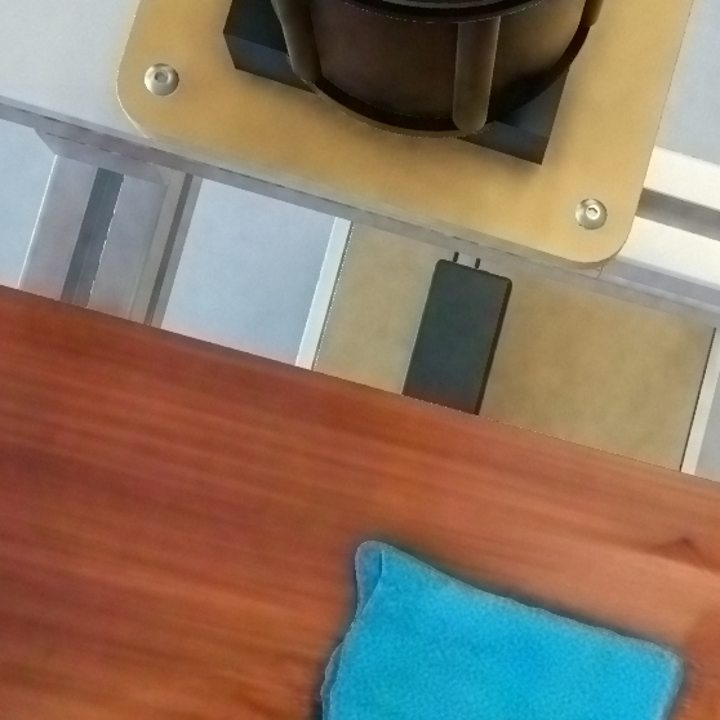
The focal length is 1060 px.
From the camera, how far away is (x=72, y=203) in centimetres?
38.2

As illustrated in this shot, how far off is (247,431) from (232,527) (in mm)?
30

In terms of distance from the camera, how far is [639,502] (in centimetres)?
33.5

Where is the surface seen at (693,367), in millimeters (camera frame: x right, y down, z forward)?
(305, 4, 950)

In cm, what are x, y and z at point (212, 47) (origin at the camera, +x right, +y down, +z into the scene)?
(-3.7, -8.2, 31.4)

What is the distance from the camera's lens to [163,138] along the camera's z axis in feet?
1.025

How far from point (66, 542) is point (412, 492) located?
10.7cm

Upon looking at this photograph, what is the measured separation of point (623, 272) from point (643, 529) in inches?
3.25

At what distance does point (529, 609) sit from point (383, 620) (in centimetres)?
4.6

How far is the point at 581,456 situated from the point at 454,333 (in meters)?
0.592

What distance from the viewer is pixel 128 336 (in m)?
0.353

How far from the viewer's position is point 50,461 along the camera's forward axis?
34.6 centimetres

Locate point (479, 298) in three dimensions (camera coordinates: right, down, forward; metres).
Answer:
(0.105, -0.052, 0.934)

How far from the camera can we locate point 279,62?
0.981 feet

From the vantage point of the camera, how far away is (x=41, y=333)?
0.354 meters

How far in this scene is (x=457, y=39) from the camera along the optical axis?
0.248 metres

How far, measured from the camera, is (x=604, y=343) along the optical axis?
3.145ft

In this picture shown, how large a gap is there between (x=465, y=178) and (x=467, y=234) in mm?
15
